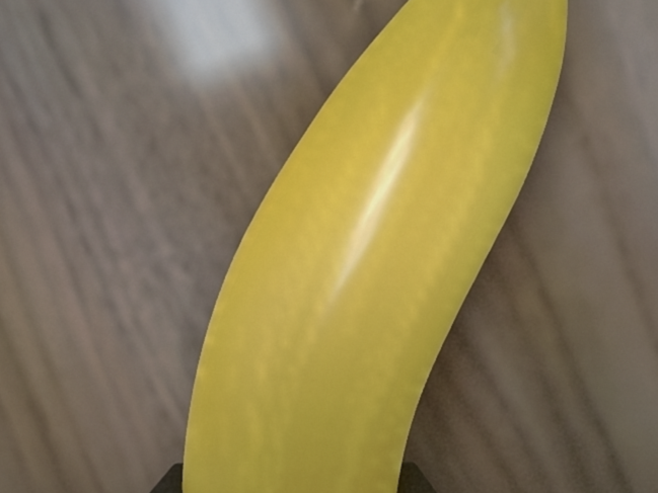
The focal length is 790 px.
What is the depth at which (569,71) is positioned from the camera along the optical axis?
0.14m

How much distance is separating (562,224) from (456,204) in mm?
49

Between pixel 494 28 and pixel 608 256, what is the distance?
6.1 cm

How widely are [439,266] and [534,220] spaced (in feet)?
0.15

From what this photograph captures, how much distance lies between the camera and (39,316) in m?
0.15

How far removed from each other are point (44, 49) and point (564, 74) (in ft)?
0.30

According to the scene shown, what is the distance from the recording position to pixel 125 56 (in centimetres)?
14.1

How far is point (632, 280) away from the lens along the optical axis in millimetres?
148

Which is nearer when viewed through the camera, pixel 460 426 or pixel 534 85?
pixel 534 85

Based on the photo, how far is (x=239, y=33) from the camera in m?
0.14

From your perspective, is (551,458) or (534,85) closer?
(534,85)

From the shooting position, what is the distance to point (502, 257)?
14.8 cm

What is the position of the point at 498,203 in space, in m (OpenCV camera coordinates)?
(0.023, -0.006, 0.108)

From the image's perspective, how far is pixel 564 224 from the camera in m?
0.15

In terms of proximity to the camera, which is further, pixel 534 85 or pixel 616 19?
pixel 616 19

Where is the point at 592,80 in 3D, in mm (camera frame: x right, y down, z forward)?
(47, -30, 141)

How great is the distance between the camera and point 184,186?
146mm
